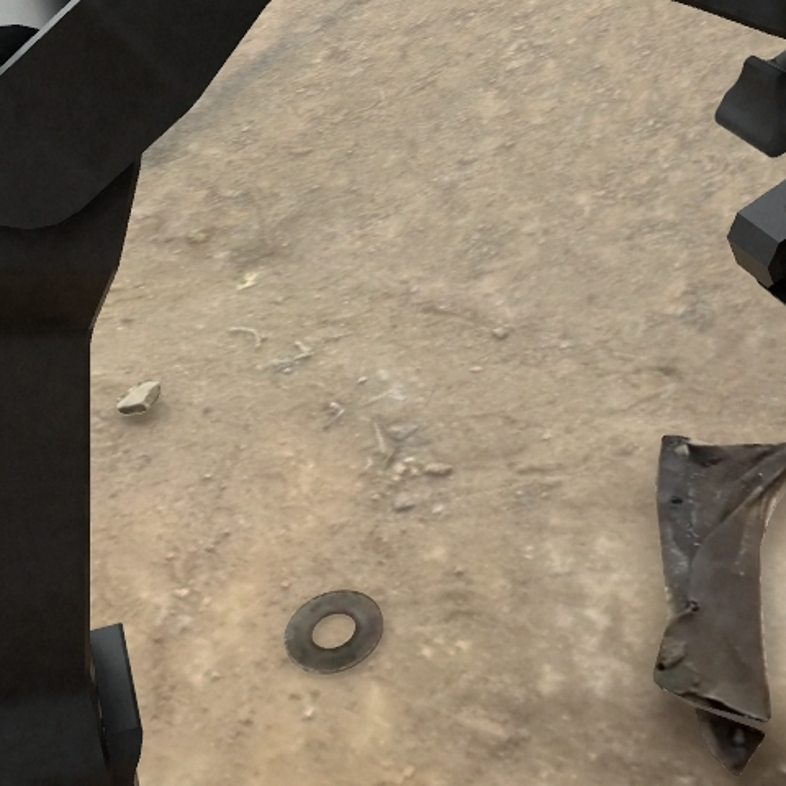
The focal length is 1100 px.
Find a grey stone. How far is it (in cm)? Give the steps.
Location: (148, 395)
Edge pixels: (119, 412), (158, 384)
Span in the image = √((158 − 119)² + (412 − 384)²) = 48 px
Real span ≈ 3.5 cm
Distance = focal length × real span / span in the image = 1100 × 3.5 / 48 = 80.2 cm
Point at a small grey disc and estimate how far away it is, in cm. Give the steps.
Location: (365, 637)
Edge pixels: (288, 654), (379, 609)
Span in the image = √((379 − 288)² + (654 − 609)²) = 102 px
Real span ≈ 5.6 cm
Distance = focal length × real span / span in the image = 1100 × 5.6 / 102 = 60.4 cm
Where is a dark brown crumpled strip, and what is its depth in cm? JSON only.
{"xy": [722, 632], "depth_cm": 54.7}
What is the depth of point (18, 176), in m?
0.261
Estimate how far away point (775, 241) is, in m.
0.493
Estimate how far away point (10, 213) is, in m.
0.265
